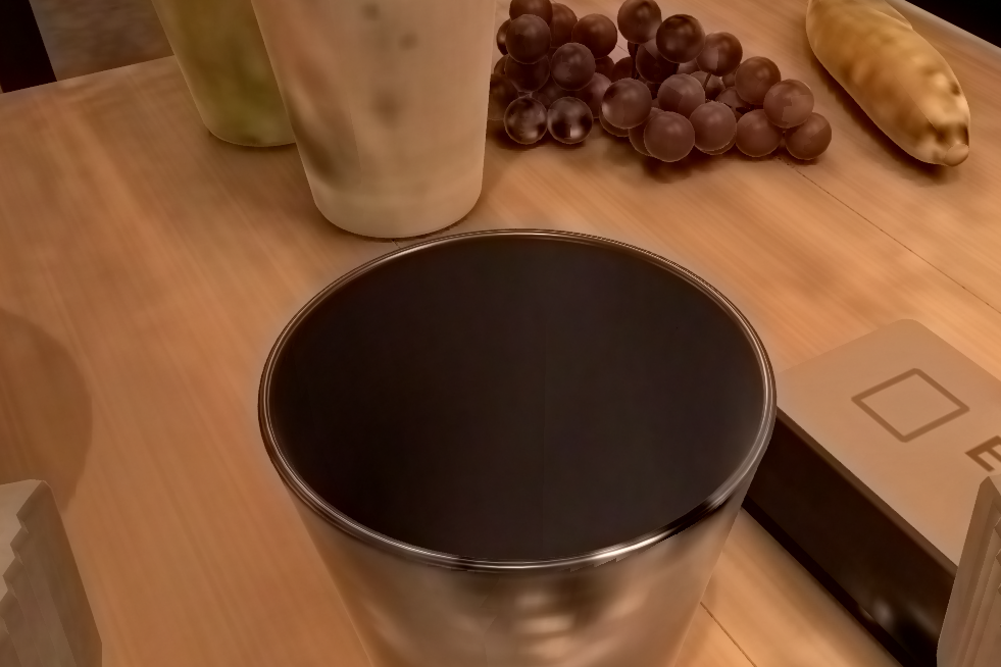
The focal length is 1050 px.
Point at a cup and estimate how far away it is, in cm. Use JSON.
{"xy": [486, 446], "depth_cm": 20.5}
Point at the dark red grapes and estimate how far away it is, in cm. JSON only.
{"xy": [658, 107], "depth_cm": 39.6}
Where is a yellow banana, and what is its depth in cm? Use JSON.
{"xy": [907, 64], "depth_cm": 38.8}
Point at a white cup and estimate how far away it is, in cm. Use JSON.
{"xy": [353, 56], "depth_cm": 30.4}
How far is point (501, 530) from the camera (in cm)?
21.9
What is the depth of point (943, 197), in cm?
38.1
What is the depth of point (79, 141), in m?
0.406
